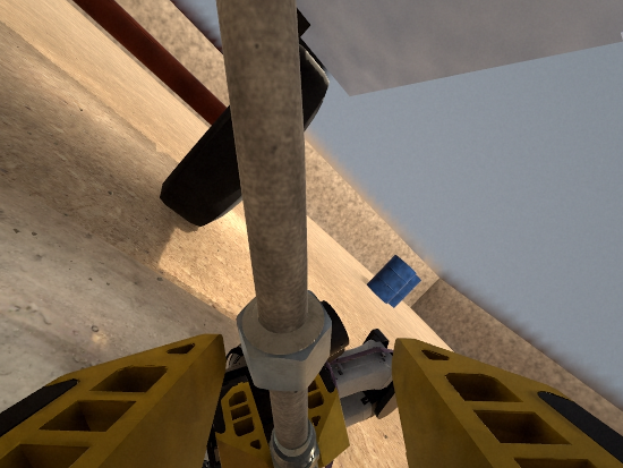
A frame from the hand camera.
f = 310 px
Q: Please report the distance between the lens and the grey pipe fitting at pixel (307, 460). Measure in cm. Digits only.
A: 14.7
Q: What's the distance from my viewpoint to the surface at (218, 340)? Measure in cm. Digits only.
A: 8.9
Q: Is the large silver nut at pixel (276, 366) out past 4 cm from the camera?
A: Yes.
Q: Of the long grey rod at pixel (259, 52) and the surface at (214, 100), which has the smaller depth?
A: long grey rod at pixel (259, 52)
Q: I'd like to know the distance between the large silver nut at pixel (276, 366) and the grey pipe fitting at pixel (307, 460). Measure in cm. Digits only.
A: 8.8
